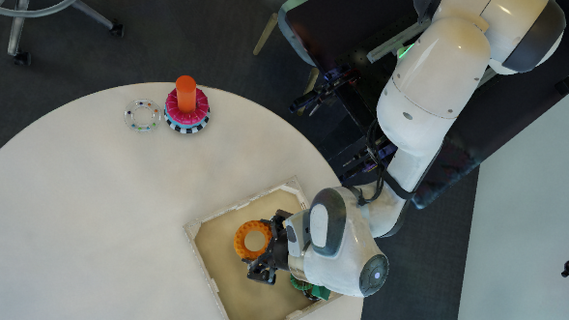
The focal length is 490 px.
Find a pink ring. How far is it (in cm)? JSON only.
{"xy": [181, 117], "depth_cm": 110.4}
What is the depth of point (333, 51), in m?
1.305
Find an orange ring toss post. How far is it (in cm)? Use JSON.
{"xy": [186, 88], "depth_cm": 100.6}
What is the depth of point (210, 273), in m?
1.119
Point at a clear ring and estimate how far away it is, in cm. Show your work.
Position in the image: (145, 101)
Edge pixels: (142, 98), (142, 133)
Size in pixels = 133 − 98 = 35 px
Actual size ≈ 8.3 cm
Distance from the camera = focal length × actual size / size in pixels = 490 × 8.3 / 35 = 116.2 cm
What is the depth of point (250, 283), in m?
1.137
